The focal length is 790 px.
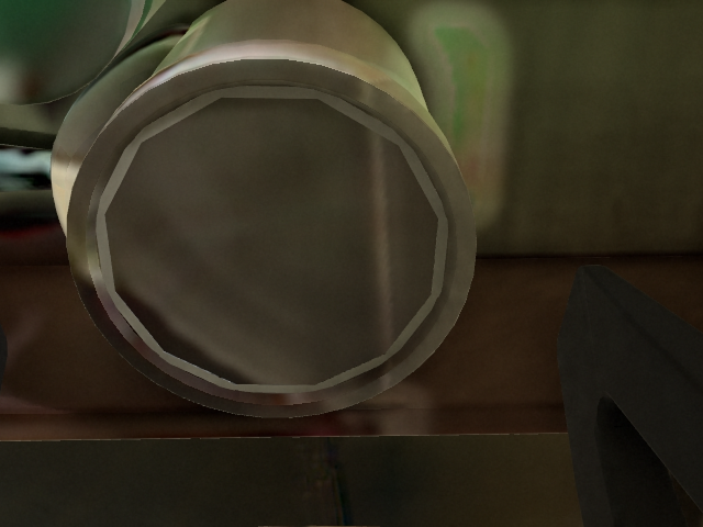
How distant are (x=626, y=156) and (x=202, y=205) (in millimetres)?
87

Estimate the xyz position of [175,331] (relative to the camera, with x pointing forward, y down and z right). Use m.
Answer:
(0.108, 0.009, -0.024)

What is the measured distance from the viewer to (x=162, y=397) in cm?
12.2

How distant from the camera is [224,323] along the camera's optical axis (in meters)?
0.11

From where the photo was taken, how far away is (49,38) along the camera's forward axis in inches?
3.46

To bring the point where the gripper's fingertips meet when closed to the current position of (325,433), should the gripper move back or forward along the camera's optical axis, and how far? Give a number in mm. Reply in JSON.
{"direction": "forward", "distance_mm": 28}

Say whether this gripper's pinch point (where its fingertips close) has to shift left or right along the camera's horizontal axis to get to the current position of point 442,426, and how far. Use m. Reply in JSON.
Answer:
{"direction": "right", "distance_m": 0.022}

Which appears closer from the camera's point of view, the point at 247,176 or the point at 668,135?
the point at 247,176

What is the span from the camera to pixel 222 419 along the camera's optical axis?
0.12 m

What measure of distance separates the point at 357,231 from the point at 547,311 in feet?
0.18

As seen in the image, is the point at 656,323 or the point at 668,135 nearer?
the point at 656,323

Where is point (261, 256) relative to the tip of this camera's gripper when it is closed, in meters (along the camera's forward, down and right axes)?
(0.009, -0.006, -0.003)

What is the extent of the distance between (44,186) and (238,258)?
0.06 metres

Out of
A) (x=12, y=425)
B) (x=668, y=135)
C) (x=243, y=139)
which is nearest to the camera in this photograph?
(x=243, y=139)

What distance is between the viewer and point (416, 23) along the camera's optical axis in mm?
136

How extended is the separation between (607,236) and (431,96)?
0.153 feet

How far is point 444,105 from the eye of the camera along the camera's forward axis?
14.3cm

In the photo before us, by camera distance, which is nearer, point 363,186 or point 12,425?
point 363,186

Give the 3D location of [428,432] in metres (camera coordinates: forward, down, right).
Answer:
(0.122, 0.026, 0.012)

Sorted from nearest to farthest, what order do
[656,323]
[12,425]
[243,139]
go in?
[656,323], [243,139], [12,425]

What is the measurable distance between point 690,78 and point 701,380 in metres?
0.10

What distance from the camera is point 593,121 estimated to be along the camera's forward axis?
0.15m

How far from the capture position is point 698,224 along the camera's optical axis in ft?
0.52

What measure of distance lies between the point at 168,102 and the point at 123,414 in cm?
5.2

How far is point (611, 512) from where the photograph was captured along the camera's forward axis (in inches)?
3.19

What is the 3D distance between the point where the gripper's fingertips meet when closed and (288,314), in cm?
1.4

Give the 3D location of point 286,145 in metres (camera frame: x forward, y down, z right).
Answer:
(0.095, -0.014, -0.008)
